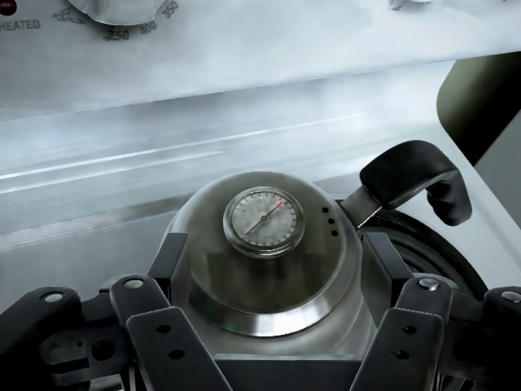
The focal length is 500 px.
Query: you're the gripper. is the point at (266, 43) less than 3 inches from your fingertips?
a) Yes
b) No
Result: b)
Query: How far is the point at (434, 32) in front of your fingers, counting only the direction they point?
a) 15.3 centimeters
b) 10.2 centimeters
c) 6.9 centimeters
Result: a)
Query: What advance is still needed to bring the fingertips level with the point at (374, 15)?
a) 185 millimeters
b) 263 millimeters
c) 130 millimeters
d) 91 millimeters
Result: c)
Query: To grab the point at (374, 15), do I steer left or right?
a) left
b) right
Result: b)
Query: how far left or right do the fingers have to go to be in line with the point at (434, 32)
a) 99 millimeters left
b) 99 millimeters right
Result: b)
